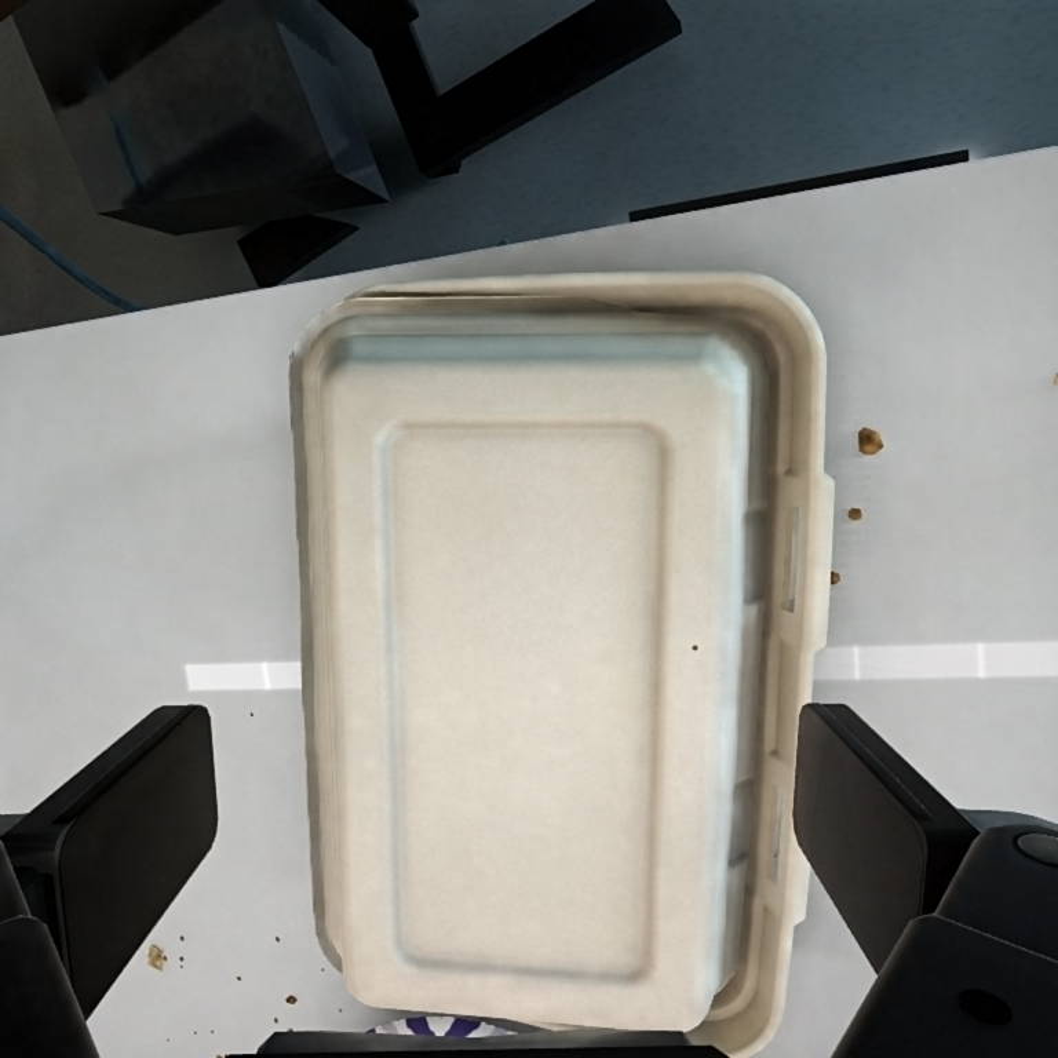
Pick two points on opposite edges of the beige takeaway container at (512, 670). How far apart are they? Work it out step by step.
Physical size ≈ 15.7 cm
Edge pixels: (301, 678), (814, 659)
Size in pixels = √((814 − 301)² + (678 − 659)²) = 513 px
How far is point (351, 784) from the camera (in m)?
0.224
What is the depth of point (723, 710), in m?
0.212
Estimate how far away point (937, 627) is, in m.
0.250
